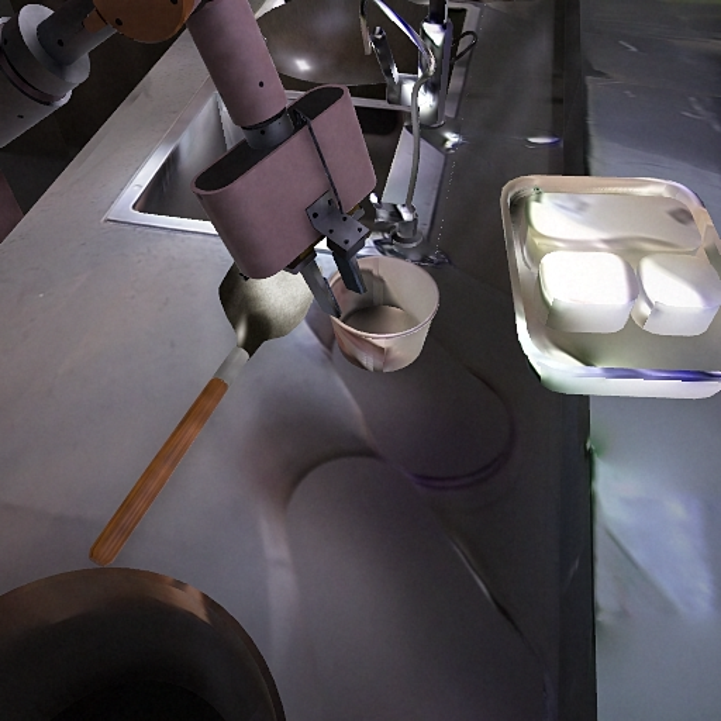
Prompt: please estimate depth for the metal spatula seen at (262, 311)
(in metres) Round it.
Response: 0.69 m.

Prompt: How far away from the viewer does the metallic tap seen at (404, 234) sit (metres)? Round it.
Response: 0.78 m.

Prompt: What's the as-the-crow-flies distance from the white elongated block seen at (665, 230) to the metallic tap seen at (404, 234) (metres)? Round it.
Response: 0.31 m.

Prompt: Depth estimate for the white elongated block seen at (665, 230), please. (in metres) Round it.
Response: 0.55 m.

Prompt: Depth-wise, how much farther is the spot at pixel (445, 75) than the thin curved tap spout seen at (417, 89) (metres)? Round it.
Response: 0.25 m.

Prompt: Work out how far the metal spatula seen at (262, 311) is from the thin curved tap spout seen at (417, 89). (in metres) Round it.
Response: 0.28 m.

